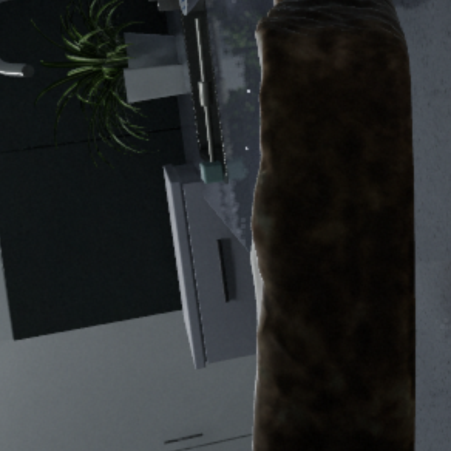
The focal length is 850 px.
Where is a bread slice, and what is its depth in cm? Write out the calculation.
Location: (331, 397)
Endpoints: (252, 241), (415, 241)
Apparent size = 415 - 252 = 163 px
True size: about 1.8 cm
Depth = focal length * true size / apparent size = 850 * 1.8 / 163 = 9.4 cm
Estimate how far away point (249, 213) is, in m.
1.13
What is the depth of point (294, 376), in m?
0.09
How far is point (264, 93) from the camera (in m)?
0.10
